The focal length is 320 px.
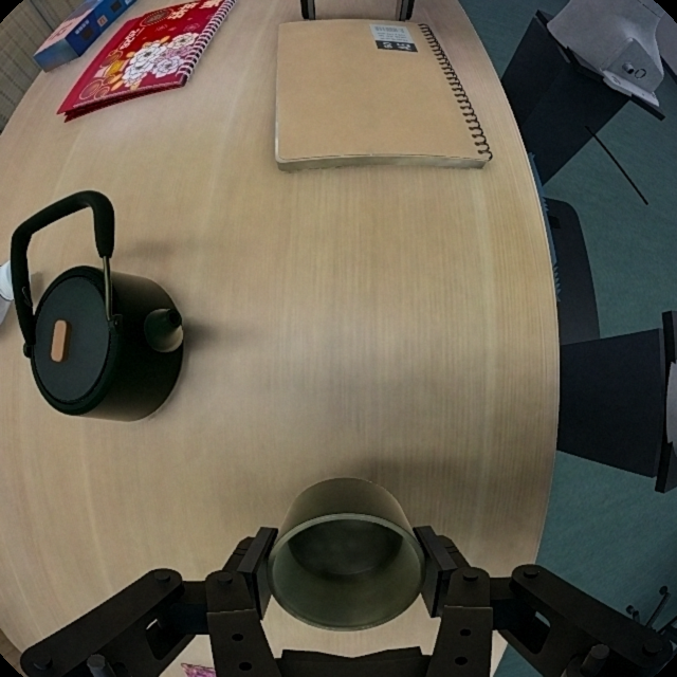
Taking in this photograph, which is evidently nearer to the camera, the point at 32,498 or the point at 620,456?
the point at 32,498

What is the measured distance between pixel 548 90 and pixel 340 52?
33.6 cm

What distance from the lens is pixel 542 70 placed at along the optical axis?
28.4 centimetres

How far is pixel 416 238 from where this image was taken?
190 millimetres

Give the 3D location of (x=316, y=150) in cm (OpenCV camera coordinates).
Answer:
(-1.4, -12.3, 18.4)

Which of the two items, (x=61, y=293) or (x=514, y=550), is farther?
(x=514, y=550)

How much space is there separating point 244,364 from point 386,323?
86mm

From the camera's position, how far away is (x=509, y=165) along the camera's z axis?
0.652 ft

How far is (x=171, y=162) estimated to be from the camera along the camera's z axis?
0.197 metres

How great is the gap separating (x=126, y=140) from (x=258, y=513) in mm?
318

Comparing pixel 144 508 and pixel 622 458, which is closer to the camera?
pixel 144 508

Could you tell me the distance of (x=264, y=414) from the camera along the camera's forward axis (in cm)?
17.7

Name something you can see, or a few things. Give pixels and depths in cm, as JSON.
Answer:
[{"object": "black container", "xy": [130, 361], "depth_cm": 13.1}, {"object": "small cup", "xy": [361, 552], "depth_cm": 12.1}, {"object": "red calendar", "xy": [124, 67], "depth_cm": 19.7}, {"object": "brown spiral notebook", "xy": [347, 97], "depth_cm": 19.1}]

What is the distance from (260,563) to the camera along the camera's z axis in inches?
3.29

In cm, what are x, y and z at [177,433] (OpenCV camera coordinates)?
(-10.0, 5.9, 17.5)

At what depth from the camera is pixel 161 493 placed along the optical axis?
0.170 m

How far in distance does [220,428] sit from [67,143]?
1.118 ft

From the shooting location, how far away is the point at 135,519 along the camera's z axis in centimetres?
16.7
